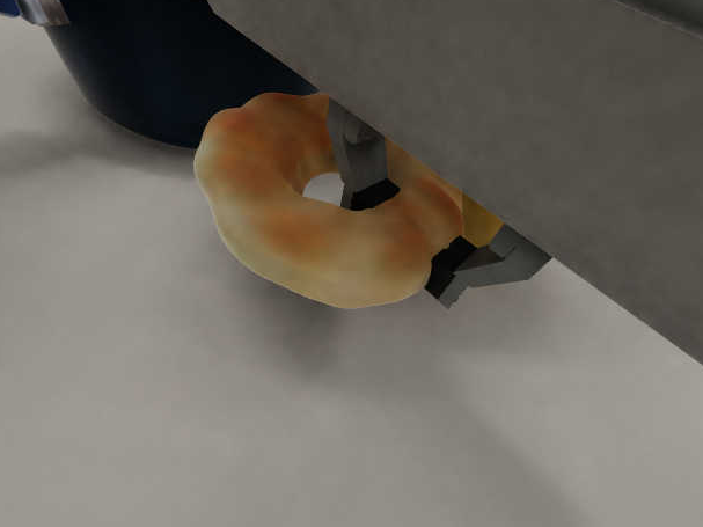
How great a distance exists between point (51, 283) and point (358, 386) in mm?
135

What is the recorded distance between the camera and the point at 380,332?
15.2 centimetres

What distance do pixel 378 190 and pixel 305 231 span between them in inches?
1.51

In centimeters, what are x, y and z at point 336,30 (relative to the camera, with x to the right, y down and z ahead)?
(-0.3, -5.5, 7.5)

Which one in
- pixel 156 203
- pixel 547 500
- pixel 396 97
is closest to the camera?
pixel 396 97

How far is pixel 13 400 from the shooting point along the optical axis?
0.369ft

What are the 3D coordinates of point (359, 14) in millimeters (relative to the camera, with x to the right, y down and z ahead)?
(3, -54, 69)

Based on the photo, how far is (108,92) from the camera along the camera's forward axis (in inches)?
7.20

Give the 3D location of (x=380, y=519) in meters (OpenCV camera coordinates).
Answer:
(0.011, 0.090, 0.106)

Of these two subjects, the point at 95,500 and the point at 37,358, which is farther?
the point at 37,358

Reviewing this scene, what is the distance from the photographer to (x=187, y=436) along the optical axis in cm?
11.3

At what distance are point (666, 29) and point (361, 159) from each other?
0.08m

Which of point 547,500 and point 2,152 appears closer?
point 547,500

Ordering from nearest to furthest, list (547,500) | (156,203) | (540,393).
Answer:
(547,500) → (540,393) → (156,203)

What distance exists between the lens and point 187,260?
15.8 centimetres

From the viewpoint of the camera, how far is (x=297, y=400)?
0.13m

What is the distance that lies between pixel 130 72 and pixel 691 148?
0.22 m

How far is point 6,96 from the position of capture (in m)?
0.21

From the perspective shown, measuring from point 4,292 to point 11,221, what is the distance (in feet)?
0.13

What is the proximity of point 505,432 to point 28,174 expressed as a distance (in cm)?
26.5

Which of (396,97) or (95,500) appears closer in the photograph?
(396,97)

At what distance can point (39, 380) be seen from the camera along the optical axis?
117 mm

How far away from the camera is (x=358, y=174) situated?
11.0 cm
